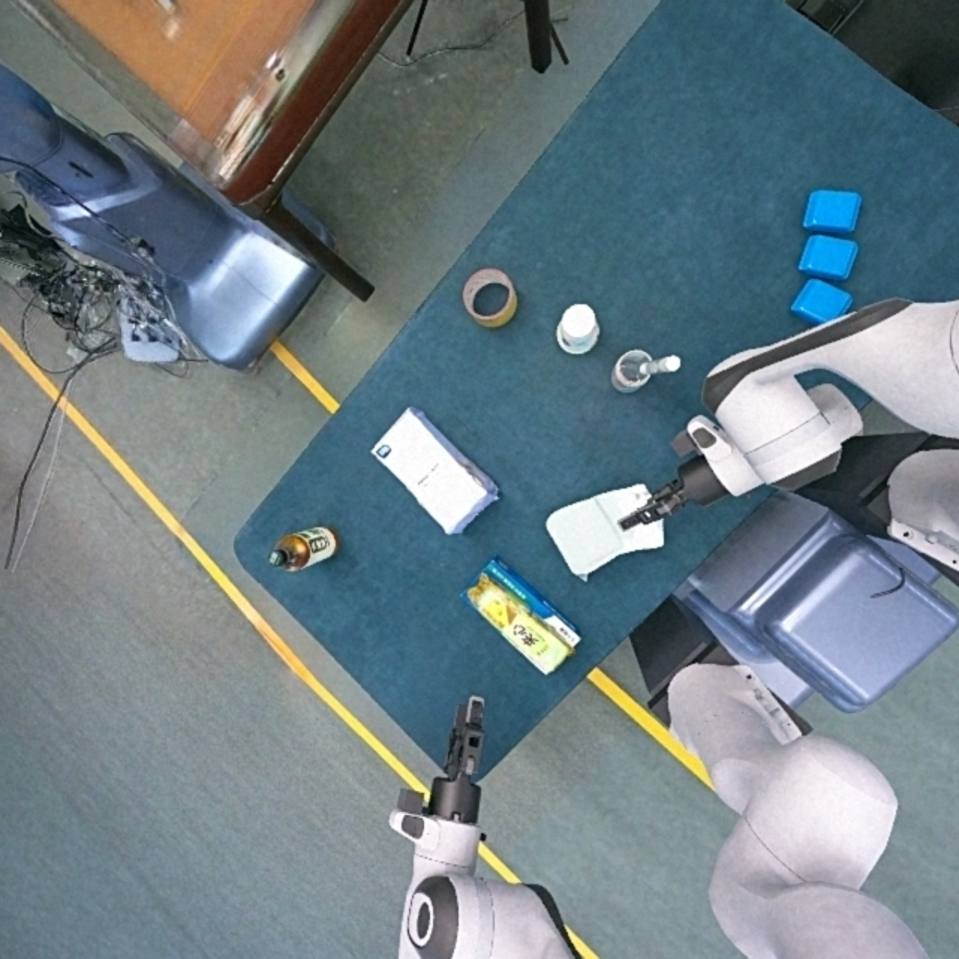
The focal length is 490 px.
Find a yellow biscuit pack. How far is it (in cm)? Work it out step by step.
Position in the image: (514, 630)
Endpoints: (476, 584), (562, 662)
Apparent size = sqrt((562 - 476)**2 + (662 - 584)**2) = 116 px
True size ~ 19.7 cm
Depth = focal length * true size / apparent size = 490 * 19.7 / 116 = 83.2 cm
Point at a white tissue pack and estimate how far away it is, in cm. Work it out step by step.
Position in the image: (462, 487)
Endpoints: (391, 428), (477, 515)
Apparent size = sqrt((477 - 391)**2 + (515 - 428)**2) = 122 px
True size ~ 22.2 cm
Depth = focal length * true size / apparent size = 490 * 22.2 / 122 = 89.2 cm
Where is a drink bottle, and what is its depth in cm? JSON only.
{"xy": [297, 544], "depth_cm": 87.1}
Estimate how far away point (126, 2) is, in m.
1.065
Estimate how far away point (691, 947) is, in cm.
164.1
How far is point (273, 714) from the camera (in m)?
1.922
